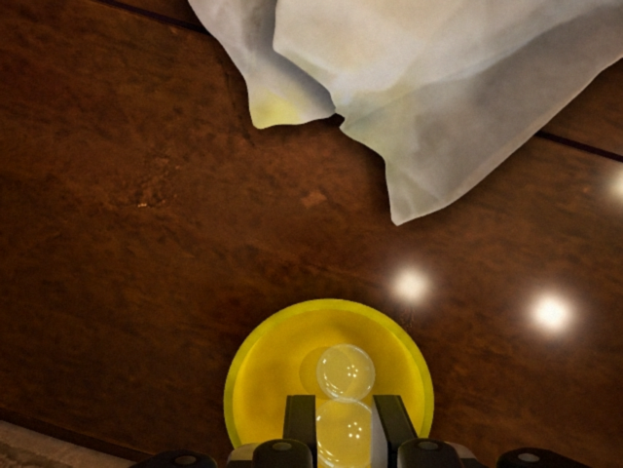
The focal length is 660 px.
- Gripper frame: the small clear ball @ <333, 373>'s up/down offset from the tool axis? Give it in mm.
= up 6
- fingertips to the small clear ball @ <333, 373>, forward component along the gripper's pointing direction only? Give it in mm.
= 35
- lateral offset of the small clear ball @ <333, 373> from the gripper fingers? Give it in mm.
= left 2
